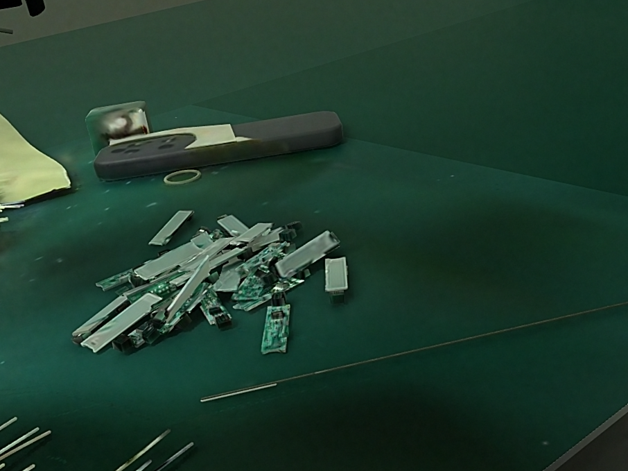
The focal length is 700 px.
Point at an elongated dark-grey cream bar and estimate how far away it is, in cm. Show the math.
Location: (296, 134)
Opposite edges: (93, 162), (341, 123)
Span in pixels = sqrt((341 - 93)**2 + (162 - 123)**2) = 251 px
Real span ~ 15.6 cm
Depth = focal length * real span / span in pixels = 700 * 15.6 / 251 = 43.5 cm
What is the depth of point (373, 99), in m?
0.520
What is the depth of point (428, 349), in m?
0.231
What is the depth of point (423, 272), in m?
0.277
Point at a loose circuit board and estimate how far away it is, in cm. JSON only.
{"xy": [177, 223], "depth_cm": 35.0}
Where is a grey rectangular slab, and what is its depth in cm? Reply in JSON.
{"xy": [303, 252], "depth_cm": 29.0}
